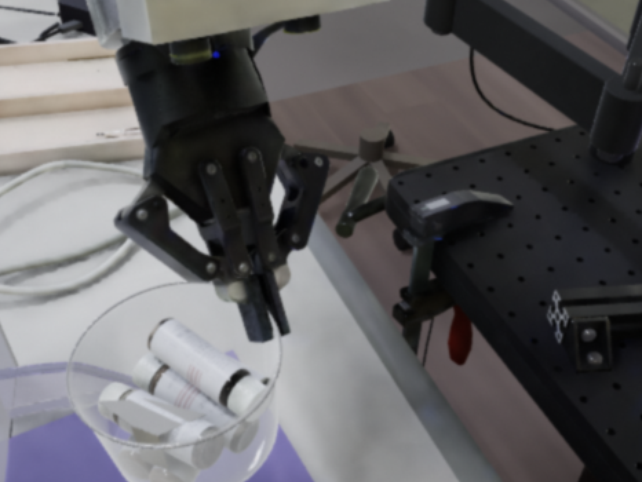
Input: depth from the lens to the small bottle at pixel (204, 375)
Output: 466 mm
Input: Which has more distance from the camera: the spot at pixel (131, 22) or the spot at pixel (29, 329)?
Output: the spot at pixel (29, 329)
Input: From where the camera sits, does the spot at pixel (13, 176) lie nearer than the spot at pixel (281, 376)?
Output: nope
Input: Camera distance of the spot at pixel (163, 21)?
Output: 365 mm
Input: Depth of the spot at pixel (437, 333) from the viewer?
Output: 1680 mm
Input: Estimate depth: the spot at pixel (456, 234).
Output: 750 mm
